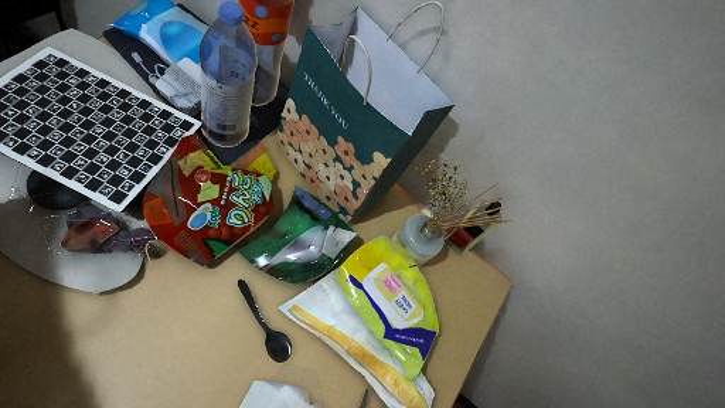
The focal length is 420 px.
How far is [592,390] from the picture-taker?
0.95 metres

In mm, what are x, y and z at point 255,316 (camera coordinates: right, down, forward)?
(-161, 169, 631)

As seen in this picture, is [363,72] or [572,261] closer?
[363,72]

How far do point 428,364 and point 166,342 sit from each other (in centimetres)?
40.1

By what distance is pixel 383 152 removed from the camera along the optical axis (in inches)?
22.92

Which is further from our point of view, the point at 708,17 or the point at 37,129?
the point at 37,129

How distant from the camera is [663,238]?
0.60 metres

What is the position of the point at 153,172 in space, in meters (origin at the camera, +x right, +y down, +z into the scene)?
(-0.318, -0.048, 0.638)

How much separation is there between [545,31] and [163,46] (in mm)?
650

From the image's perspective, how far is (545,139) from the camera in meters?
0.61

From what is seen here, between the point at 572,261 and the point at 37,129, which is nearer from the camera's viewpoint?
the point at 37,129

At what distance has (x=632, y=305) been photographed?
721 mm

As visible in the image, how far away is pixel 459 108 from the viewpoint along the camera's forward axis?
66.0 cm

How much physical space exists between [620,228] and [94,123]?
0.83 meters

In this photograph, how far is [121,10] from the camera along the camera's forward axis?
104.7cm

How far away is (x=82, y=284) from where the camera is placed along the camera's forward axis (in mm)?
576

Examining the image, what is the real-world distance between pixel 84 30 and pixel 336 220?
1.09 metres
